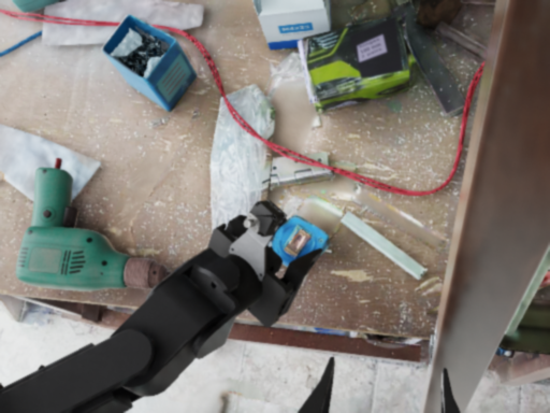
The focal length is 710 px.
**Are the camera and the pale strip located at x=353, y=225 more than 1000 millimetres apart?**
no

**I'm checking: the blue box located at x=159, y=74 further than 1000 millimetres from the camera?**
no

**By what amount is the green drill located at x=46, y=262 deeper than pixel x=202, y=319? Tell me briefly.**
Roughly 168 millimetres.

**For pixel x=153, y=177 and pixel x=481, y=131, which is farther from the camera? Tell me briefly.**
pixel x=153, y=177

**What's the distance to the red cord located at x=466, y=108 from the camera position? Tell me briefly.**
Approximately 831 millimetres.

